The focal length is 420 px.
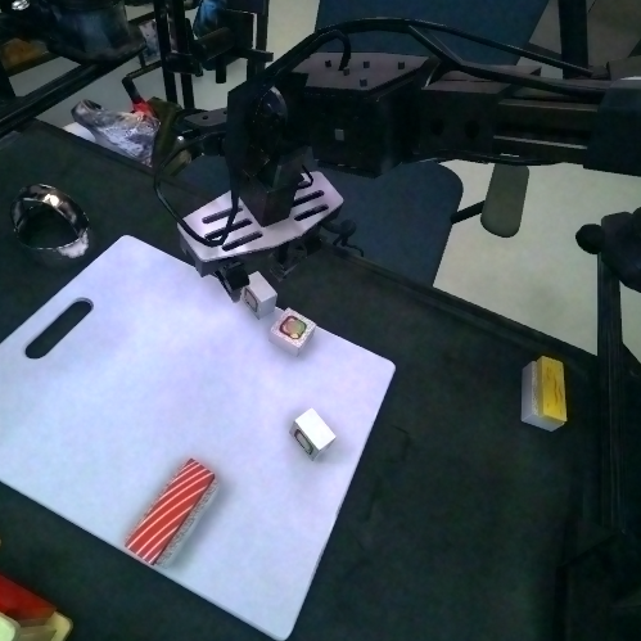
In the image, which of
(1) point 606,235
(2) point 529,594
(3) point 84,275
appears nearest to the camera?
(2) point 529,594

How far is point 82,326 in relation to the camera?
0.438 meters

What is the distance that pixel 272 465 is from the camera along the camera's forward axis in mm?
394

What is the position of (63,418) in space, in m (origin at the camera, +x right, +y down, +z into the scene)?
(-0.233, 0.088, 0.386)

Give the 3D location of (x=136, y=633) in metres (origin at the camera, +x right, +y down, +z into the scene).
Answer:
(-0.137, 0.233, 0.315)

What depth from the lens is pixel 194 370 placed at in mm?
433

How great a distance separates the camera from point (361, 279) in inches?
21.51

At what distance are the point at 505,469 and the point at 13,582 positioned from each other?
43.5 cm

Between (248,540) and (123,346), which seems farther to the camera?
(123,346)

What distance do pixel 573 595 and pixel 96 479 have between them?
0.412 meters

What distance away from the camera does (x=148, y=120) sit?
746 mm

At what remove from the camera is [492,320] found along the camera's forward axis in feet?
1.794

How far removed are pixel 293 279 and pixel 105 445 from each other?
270mm

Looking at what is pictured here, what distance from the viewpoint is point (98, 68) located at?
2.229ft

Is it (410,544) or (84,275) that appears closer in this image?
(410,544)

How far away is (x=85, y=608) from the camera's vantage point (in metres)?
0.319

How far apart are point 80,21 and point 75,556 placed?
724 millimetres
